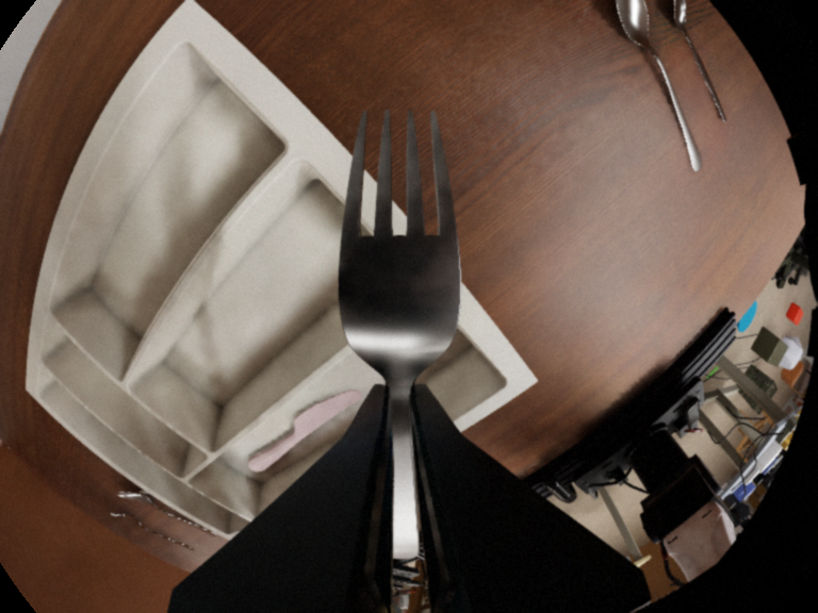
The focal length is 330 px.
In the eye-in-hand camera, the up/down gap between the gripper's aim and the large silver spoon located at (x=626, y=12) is twenty-one centimetres up.
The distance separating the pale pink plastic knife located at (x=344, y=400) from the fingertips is nineteen centimetres.
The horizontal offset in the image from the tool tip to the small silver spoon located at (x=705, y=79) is twenty-nine centimetres right.
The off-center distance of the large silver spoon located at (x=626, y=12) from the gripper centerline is eighteen centimetres right.
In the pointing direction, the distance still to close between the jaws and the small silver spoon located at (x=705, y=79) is sixteen centimetres.
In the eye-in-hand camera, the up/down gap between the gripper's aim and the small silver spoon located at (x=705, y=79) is eighteen centimetres up.
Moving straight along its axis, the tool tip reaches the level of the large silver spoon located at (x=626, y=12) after fifteen centimetres.
